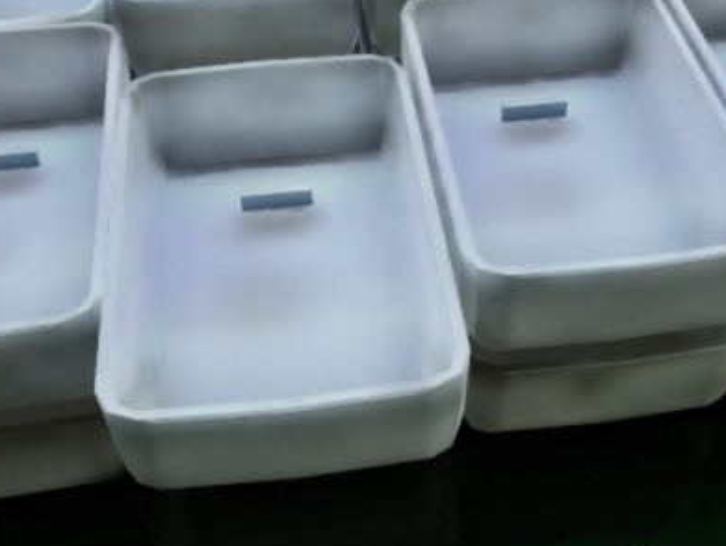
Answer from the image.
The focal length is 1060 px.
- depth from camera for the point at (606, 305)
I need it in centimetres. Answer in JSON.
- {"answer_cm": 12.4}
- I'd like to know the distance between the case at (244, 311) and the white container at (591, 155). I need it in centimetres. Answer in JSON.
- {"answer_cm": 5.7}
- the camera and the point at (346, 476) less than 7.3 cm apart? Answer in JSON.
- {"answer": false}
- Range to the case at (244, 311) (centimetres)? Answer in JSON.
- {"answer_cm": 13.7}
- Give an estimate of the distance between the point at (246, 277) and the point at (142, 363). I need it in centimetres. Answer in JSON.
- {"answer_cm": 2.1}
